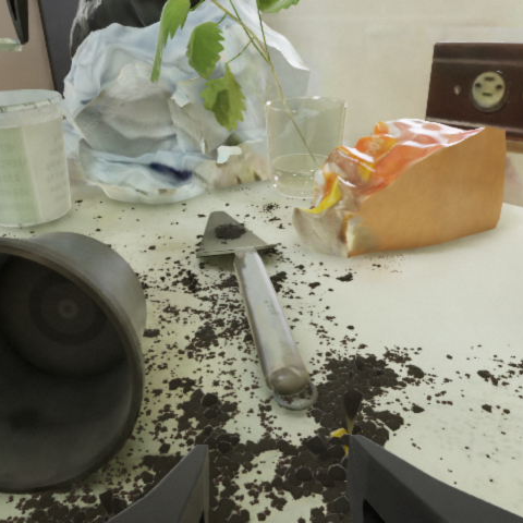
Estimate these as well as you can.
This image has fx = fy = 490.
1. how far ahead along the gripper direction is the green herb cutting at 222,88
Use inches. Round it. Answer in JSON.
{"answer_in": 14}
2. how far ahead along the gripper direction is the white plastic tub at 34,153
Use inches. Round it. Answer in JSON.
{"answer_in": 13}
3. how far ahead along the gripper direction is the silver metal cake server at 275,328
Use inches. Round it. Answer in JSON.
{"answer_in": 6}
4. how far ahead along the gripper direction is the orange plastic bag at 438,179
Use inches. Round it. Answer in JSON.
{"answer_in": 9}
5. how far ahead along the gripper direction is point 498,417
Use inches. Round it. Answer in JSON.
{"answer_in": 4}
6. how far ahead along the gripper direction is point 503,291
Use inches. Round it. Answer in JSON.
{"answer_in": 8}
